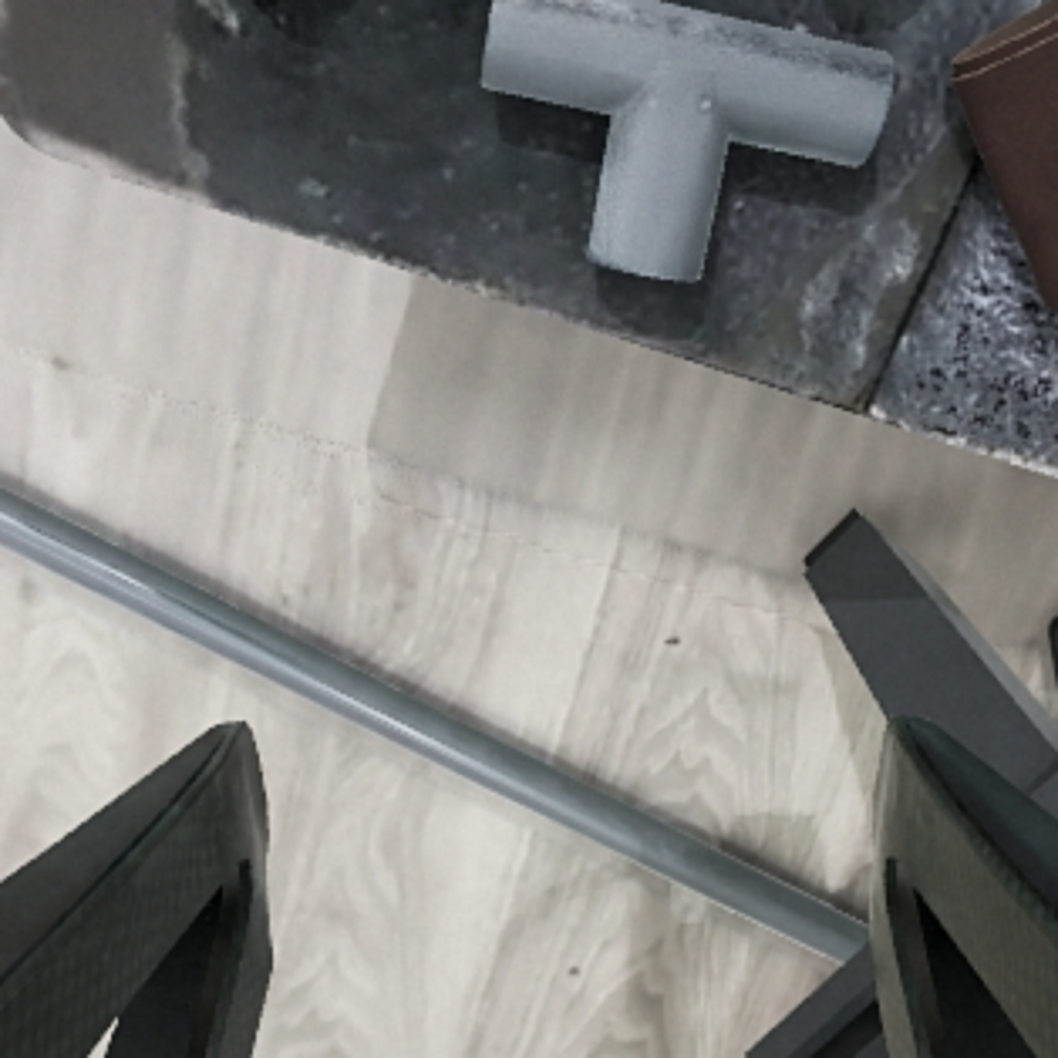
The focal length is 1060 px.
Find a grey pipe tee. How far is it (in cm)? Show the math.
Position in the image: (719, 65)
Edge pixels: (641, 275), (700, 10)
Apparent size = √((700 − 641)² + (275 − 10)²) = 271 px
Physical size ≈ 5.6 cm
Depth = focal length × physical size / apparent size = 1060 × 5.6 / 271 = 21.9 cm
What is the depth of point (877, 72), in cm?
22.4
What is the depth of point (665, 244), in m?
0.230
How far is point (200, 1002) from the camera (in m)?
0.086
